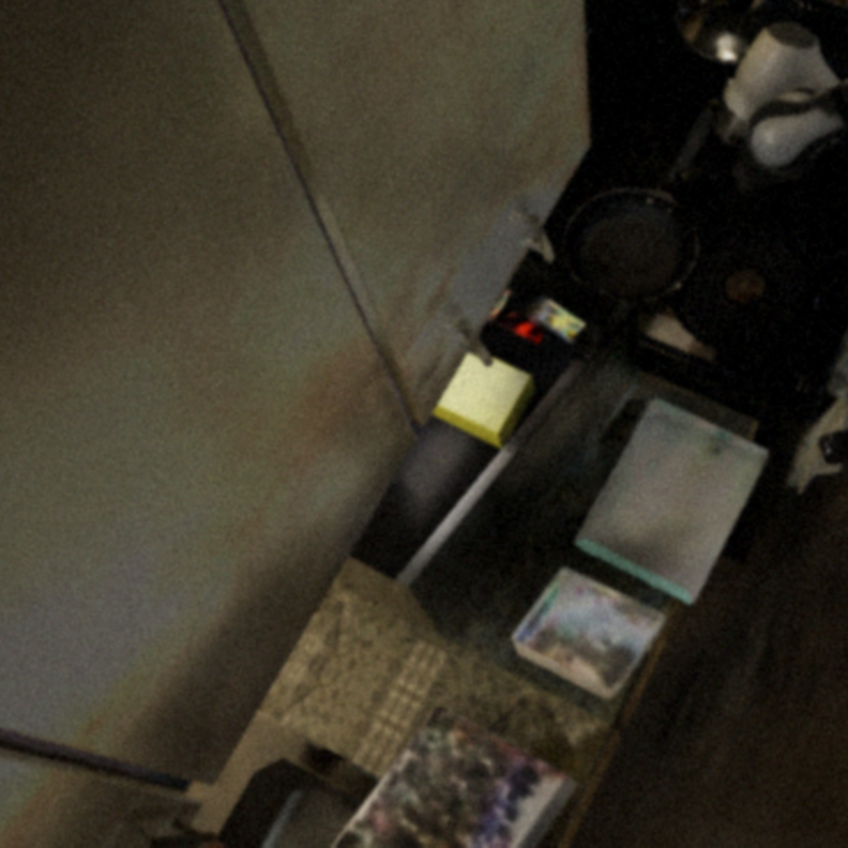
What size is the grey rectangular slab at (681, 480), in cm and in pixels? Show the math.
True size ≈ 27.2 cm
Edges: (632, 575), (710, 424)
Size in pixels = √((710 − 632)² + (575 − 424)²) = 170 px
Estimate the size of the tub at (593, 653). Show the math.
True size ≈ 16.5 cm
Edges: (534, 604), (640, 660)
Size in pixels = √((640 − 534)² + (660 − 604)²) = 120 px
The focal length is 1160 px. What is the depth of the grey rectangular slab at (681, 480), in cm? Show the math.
Distance = focal length × true size ÷ size in pixels = 1160 × 27.2 ÷ 170 = 185.6 cm
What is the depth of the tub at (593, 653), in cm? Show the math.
Distance = focal length × true size ÷ size in pixels = 1160 × 16.5 ÷ 120 = 159.5 cm
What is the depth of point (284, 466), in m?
0.96
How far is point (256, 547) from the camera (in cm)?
97.5
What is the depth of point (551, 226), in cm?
193.0
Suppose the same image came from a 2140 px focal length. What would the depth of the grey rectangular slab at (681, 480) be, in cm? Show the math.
Distance = focal length × true size ÷ size in pixels = 2140 × 27.2 ÷ 170 = 342.4 cm
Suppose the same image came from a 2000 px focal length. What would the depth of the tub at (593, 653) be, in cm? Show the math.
Distance = focal length × true size ÷ size in pixels = 2000 × 16.5 ÷ 120 = 275.0 cm
